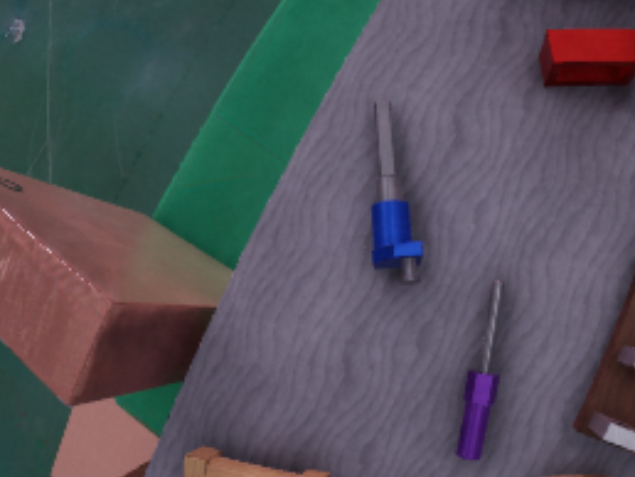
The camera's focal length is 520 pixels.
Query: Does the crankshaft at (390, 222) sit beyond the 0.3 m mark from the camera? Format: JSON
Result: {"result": false}
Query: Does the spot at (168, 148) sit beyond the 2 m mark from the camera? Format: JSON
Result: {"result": false}
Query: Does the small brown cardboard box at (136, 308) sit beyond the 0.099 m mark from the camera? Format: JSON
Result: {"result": true}
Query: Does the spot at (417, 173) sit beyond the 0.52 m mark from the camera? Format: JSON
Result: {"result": false}
